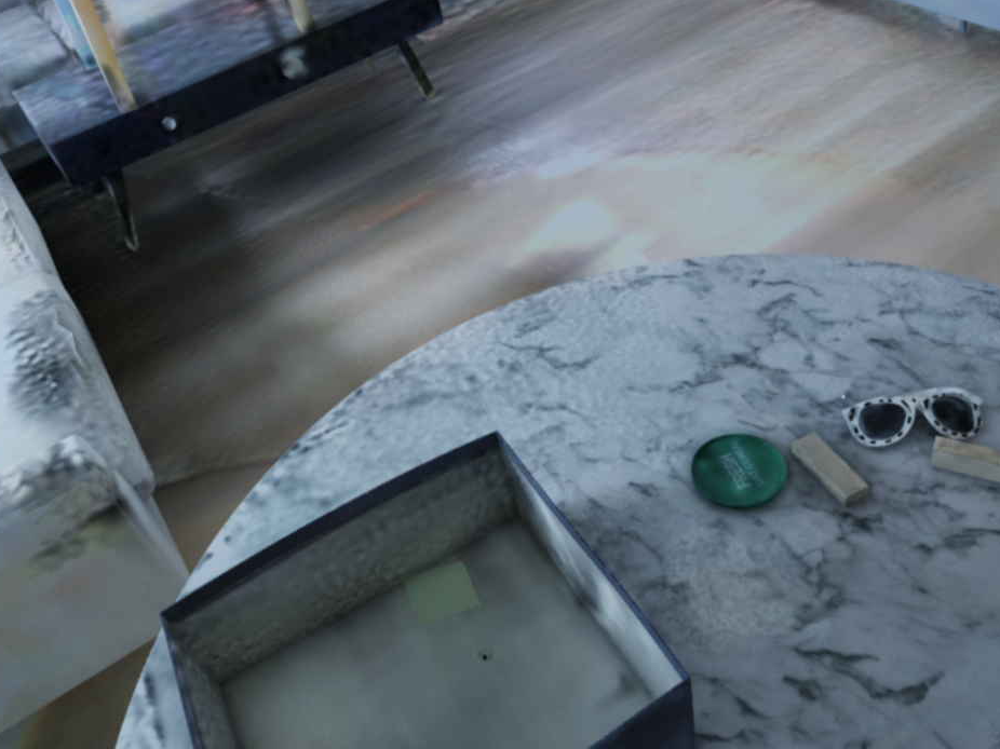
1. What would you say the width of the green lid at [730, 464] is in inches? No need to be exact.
3
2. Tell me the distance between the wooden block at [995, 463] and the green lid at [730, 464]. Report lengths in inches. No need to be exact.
9
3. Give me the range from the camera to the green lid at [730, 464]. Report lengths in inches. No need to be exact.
33
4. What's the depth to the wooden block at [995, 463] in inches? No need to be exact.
30
